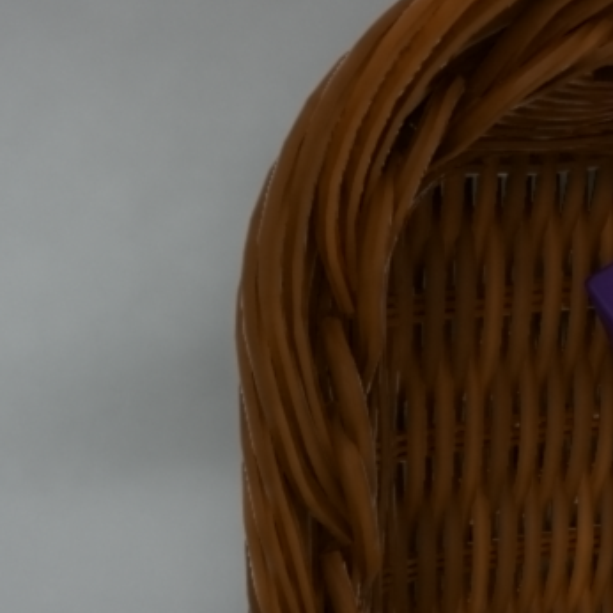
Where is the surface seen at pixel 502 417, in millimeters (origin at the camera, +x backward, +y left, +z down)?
(-172, -35, 20)

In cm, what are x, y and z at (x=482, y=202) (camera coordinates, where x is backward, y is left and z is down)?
(-15.9, -2.9, -1.7)

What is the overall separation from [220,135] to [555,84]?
0.082m

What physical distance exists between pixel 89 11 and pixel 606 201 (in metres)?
0.092

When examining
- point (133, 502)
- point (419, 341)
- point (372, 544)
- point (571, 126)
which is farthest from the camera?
point (133, 502)

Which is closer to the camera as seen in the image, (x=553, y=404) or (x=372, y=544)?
(x=372, y=544)

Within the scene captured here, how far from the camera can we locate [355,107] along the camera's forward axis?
0.095 meters

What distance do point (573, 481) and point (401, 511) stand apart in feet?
0.111

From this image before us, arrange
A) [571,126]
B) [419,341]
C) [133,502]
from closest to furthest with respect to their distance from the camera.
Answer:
[571,126] → [419,341] → [133,502]

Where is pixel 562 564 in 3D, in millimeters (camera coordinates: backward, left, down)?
(-185, -50, 50)

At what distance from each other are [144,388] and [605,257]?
0.088m

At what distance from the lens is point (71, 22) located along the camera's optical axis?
16.3cm

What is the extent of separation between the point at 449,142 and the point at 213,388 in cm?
9.5

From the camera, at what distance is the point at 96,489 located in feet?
0.620

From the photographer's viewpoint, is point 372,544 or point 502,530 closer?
point 372,544

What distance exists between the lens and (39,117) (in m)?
0.167

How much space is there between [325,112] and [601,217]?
3.37 inches

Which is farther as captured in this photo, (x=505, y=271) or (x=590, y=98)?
(x=505, y=271)

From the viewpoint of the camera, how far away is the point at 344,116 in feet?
0.312

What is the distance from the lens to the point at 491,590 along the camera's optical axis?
187mm

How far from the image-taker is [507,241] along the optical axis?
0.164 meters

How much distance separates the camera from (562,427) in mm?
175

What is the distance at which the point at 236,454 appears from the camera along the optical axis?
0.192 meters
